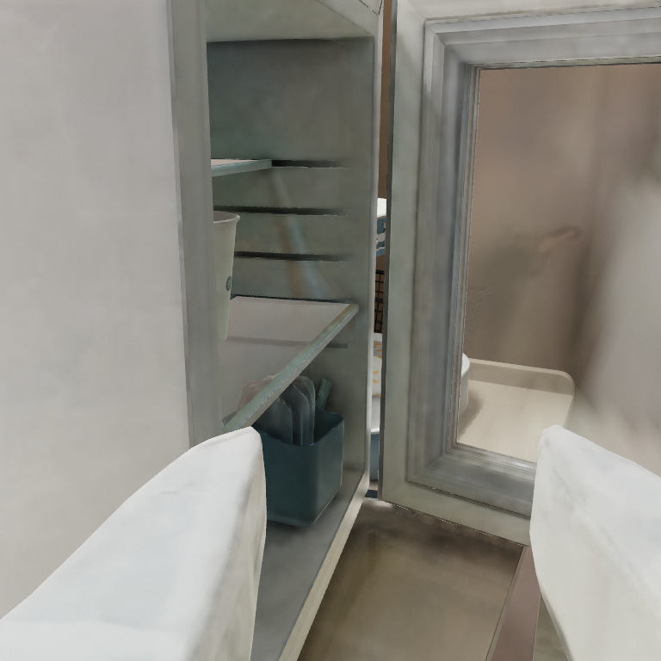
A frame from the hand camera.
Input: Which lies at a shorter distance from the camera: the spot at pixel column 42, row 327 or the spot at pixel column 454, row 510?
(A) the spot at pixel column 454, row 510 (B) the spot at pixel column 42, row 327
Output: (B) the spot at pixel column 42, row 327
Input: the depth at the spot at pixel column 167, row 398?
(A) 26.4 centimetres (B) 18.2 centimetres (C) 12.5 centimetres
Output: (A) 26.4 centimetres
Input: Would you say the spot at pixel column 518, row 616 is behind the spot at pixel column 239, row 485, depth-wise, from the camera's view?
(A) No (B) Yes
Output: (B) Yes
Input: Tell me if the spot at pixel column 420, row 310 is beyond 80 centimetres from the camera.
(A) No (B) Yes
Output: (A) No
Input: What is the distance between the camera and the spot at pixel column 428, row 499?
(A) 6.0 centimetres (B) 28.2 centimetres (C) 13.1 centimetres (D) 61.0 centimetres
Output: (D) 61.0 centimetres
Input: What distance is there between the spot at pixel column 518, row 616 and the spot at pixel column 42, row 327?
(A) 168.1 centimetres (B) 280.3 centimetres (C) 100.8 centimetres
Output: (C) 100.8 centimetres
